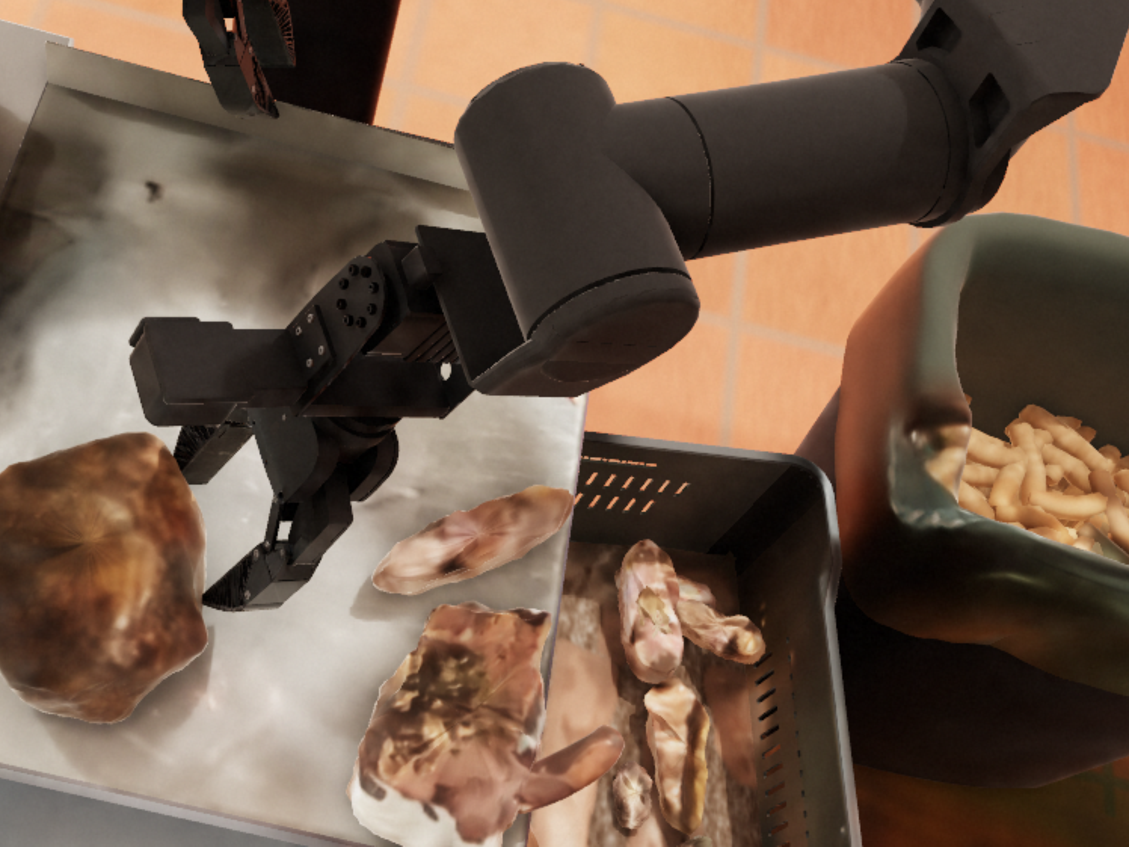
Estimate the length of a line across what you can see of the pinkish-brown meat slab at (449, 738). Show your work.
True size ≈ 13.3 cm
Edge pixels: (351, 806), (541, 676)
Size in pixels = √((541 − 351)² + (806 − 676)²) = 230 px
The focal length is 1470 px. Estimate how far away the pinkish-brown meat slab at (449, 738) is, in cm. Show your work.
Depth = focal length × true size / size in pixels = 1470 × 13.3 / 230 = 85.0 cm
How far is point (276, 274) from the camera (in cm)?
98.3
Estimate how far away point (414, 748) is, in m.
0.812
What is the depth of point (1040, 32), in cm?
64.2
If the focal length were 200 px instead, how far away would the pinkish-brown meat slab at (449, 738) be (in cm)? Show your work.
Depth = focal length × true size / size in pixels = 200 × 13.3 / 230 = 11.6 cm
